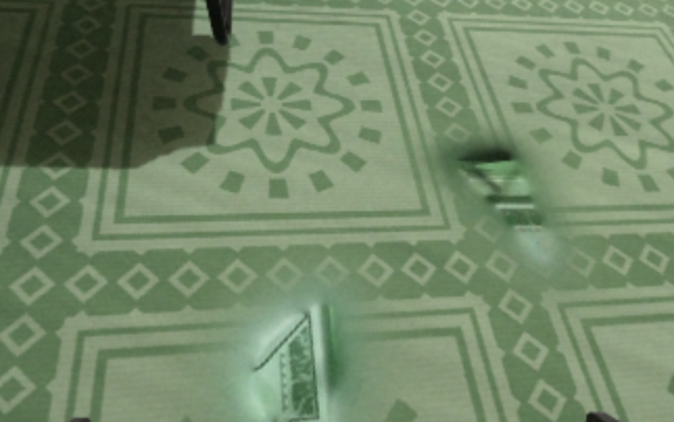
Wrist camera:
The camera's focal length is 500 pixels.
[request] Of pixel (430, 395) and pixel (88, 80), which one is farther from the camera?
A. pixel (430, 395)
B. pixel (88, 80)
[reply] B. pixel (88, 80)
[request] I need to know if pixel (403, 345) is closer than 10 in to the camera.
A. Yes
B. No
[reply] B. No
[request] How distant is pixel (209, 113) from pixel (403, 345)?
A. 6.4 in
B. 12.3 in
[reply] B. 12.3 in
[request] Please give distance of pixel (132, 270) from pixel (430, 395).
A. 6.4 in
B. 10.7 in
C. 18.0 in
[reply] B. 10.7 in
